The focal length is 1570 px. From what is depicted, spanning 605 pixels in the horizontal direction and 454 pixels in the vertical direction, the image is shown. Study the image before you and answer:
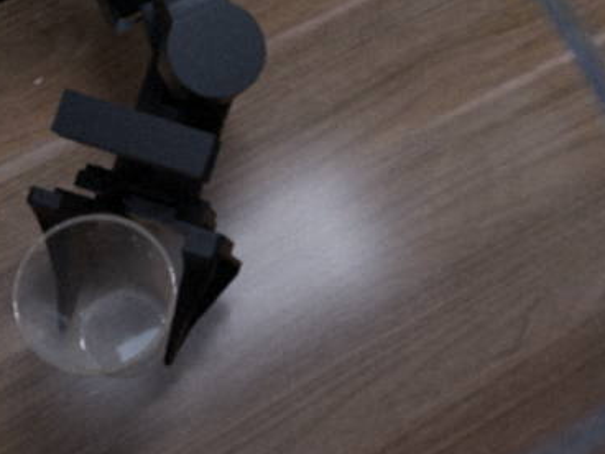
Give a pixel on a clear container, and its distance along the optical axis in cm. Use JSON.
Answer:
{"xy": [96, 301], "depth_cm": 103.9}

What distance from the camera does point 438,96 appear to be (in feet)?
3.70

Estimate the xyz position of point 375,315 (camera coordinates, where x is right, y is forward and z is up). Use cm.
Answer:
(5.0, 108.0, -6.1)

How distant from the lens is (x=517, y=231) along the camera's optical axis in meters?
1.11

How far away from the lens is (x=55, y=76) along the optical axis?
110.3 cm

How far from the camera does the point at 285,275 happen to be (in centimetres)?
108.1

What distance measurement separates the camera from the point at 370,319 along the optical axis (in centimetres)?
107.9

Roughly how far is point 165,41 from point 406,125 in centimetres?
25.8

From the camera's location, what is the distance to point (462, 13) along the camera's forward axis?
3.758 ft

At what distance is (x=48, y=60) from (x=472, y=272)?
0.33 metres

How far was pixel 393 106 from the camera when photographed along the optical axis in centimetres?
112.1

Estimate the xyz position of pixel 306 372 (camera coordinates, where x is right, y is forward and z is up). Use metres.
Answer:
(0.003, 1.065, -0.099)

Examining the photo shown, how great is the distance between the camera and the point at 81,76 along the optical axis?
1.10 meters
